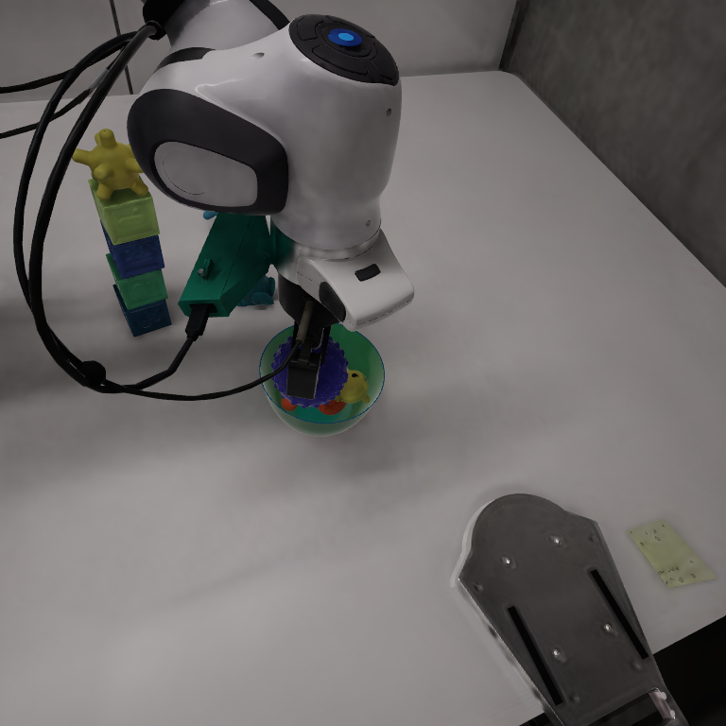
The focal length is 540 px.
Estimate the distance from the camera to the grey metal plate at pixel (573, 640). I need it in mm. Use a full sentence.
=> Along the camera's viewing axis, the grey metal plate at pixel (573, 640) is 571mm out.
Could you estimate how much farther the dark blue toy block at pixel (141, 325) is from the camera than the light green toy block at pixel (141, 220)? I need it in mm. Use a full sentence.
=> Relative to the light green toy block at pixel (141, 220), the dark blue toy block at pixel (141, 325) is further back by 121mm.
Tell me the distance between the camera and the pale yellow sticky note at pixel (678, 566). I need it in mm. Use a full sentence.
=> The estimated depth of the pale yellow sticky note at pixel (678, 566) from the camera is 654mm.
